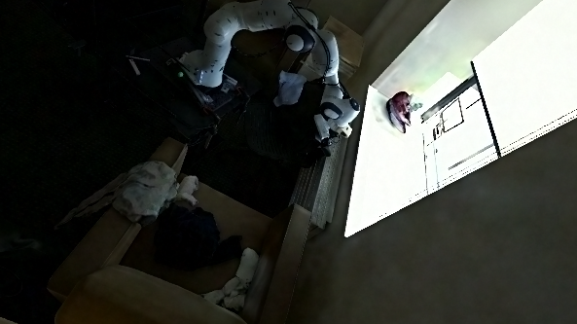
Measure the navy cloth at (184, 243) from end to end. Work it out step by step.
Real span: about 27.7 cm
Opposite edges: (177, 269), (196, 207)
Apparent span = sqrt((196 - 177)^2 + (269 - 207)^2) = 65 px
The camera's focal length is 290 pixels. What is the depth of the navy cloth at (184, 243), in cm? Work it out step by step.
Distance from the camera = focal length * real span / apparent span = 290 * 27.7 / 65 = 123.6 cm
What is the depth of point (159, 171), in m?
1.184
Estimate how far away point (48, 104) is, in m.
1.828
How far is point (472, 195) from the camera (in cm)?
82.9
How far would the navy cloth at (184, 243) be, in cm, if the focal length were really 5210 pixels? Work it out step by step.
Distance from the camera = focal length * real span / apparent span = 5210 * 27.7 / 65 = 2220.3 cm
